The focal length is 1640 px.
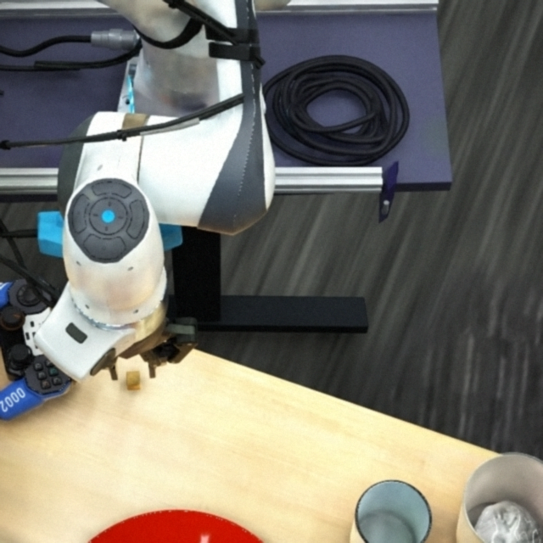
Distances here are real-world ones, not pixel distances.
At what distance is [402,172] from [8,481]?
2.283ft

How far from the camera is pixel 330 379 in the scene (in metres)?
2.81

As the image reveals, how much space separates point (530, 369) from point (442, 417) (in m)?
0.18

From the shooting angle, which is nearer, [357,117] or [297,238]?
[357,117]

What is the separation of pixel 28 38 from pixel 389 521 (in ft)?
2.85

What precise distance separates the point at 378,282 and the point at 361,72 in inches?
31.74

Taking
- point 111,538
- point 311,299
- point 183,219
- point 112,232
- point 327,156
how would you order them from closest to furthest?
point 112,232 < point 183,219 < point 111,538 < point 327,156 < point 311,299

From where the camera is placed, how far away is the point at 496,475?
5.289 ft

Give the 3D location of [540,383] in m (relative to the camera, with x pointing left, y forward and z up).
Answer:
(-0.461, 2.812, -0.192)

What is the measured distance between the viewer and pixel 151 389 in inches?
67.46

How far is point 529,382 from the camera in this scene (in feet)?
9.23

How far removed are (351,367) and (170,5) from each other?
151.7 cm

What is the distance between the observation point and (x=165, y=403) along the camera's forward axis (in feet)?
5.60

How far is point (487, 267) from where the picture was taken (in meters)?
2.90

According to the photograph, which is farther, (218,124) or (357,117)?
(357,117)

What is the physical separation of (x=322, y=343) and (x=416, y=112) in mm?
792

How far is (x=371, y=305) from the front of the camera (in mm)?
2871

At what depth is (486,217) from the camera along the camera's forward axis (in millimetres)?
2946

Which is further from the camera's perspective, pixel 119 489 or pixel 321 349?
pixel 321 349

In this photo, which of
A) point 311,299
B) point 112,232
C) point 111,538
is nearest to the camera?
point 112,232

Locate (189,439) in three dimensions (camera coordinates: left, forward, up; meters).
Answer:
(0.085, 1.692, -0.173)

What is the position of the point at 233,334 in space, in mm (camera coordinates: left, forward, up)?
(66, 2845, -110)

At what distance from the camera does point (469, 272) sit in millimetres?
2899
